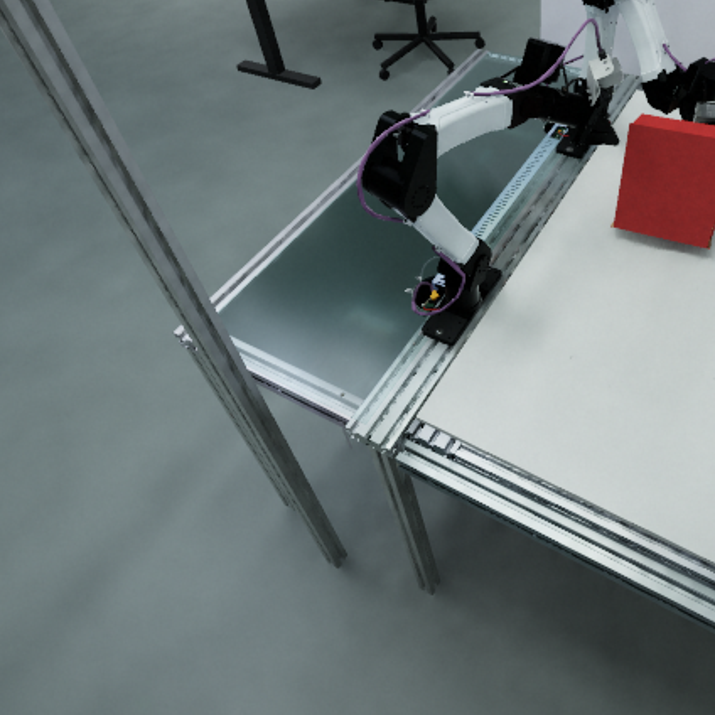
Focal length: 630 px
### Tell me the distance from the viewpoint to point x=505, y=344. (in metres)
1.10 m.

### Tell me the distance from the viewpoint to the box at x=690, y=191. (in metres)
1.03 m.

### Tell me the distance from the viewpoint to point x=223, y=348. (in metres)
1.06 m.

### Tell me the distance from the viewpoint to point x=223, y=400. (in metres)
1.47 m.

